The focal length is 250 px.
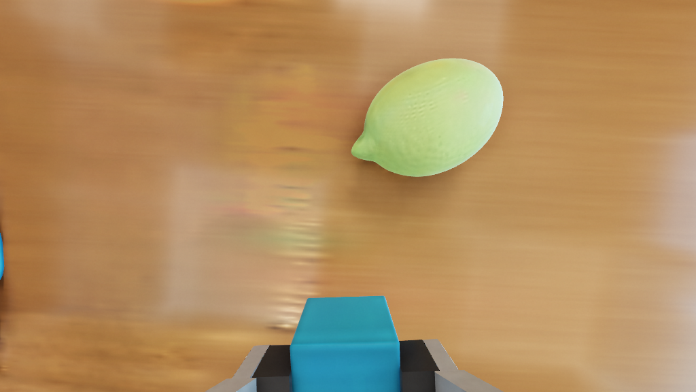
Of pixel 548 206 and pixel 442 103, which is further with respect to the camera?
pixel 548 206

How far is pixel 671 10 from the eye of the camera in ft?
0.419

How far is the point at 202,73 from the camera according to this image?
0.424ft

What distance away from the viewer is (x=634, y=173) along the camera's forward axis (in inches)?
5.26

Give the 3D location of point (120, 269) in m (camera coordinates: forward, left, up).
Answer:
(0.136, 0.126, -0.040)

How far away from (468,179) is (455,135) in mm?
54

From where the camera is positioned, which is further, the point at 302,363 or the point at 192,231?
the point at 192,231

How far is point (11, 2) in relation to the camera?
12.6 cm

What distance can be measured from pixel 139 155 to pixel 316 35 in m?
0.113

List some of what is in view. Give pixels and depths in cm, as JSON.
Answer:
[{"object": "green lime", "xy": [445, 133], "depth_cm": 8.8}]

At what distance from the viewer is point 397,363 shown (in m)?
0.064

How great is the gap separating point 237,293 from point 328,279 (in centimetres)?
5.1

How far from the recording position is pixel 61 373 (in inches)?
5.52

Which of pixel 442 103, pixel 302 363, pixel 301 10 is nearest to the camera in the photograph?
pixel 302 363

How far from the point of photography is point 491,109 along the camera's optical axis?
0.090 meters

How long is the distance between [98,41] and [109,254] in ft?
0.368

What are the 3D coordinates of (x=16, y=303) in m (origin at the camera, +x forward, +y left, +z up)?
(0.137, 0.185, -0.060)

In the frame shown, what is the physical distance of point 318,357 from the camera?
0.064 m
